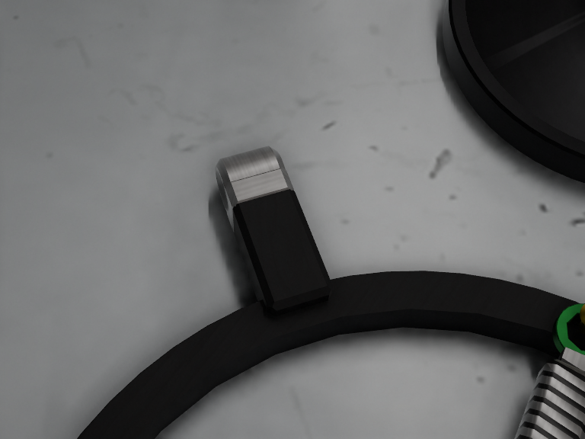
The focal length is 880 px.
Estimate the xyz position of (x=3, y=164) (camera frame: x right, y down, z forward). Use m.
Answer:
(-0.097, -0.019, 0.294)

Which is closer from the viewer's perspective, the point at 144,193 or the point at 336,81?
the point at 144,193

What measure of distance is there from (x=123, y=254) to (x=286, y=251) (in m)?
0.056

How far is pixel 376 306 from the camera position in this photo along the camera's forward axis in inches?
10.10

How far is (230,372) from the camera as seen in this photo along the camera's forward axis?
254 mm

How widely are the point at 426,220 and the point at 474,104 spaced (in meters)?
0.048

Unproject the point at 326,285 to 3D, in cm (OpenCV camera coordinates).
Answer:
(1.0, 1.9, 25.3)

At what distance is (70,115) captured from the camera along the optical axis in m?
0.305

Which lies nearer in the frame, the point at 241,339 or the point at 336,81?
the point at 241,339

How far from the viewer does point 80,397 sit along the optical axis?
0.839 ft

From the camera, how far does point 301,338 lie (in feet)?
0.849

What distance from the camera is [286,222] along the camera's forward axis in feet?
0.862

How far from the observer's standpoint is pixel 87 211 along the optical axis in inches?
11.27

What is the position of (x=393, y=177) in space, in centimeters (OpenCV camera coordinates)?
(3.4, -1.4, 29.6)

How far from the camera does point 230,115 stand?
30.7cm

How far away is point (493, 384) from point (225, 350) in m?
0.081

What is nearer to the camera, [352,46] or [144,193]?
[144,193]

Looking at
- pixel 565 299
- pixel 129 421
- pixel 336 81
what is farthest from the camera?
pixel 336 81

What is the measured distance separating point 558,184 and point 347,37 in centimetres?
9.4

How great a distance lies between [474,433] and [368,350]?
39 millimetres

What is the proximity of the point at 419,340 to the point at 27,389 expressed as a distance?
0.117 metres

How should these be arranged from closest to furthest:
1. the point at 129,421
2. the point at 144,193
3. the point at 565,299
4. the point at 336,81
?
the point at 129,421 < the point at 565,299 < the point at 144,193 < the point at 336,81

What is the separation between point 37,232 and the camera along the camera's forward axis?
0.282 m
